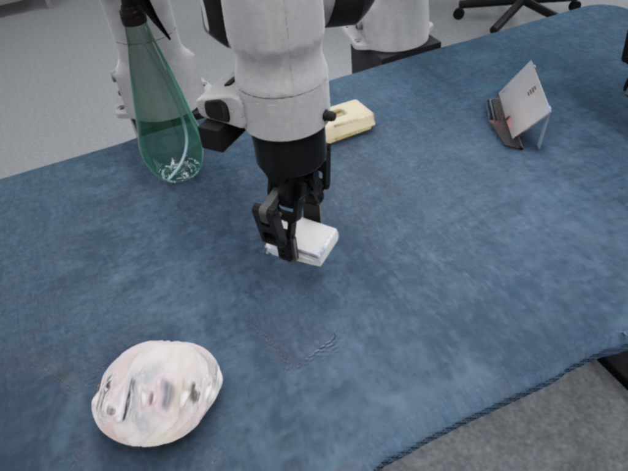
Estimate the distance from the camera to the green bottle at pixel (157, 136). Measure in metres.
0.823
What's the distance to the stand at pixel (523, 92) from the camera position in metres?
0.908
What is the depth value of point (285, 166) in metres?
0.566
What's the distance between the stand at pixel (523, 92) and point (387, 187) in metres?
0.282
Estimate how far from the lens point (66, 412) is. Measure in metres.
0.608
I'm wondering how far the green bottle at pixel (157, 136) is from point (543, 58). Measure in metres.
0.741
